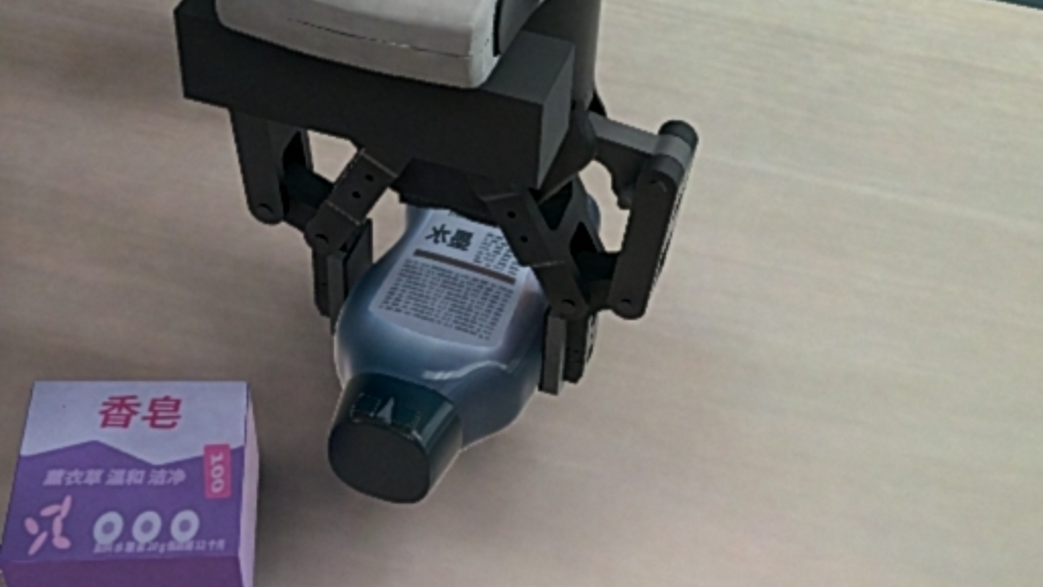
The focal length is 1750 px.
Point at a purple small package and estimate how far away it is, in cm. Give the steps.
Position in the image: (90, 553)
Opposite edges: (8, 509), (256, 509)
Size in the image = 256 − 8 = 248 px
Physical size ≈ 7.2 cm
Depth = focal length × physical size ÷ size in the image = 1750 × 7.2 ÷ 248 = 50.8 cm
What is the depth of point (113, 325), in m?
0.613
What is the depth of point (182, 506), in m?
0.516
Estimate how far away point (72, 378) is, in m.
0.595
